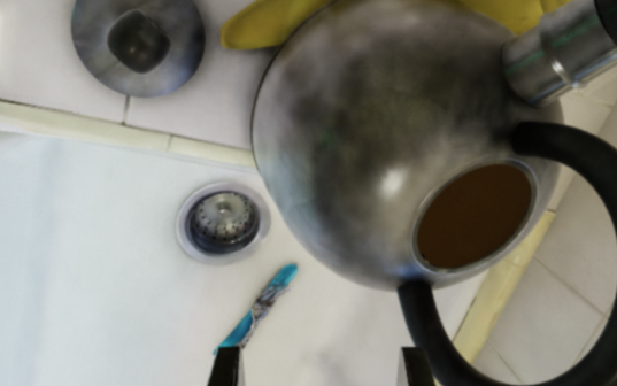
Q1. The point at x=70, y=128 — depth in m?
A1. 0.317 metres

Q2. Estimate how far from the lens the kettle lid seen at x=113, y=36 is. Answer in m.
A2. 0.258 metres

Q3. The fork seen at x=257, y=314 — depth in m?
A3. 0.640 metres

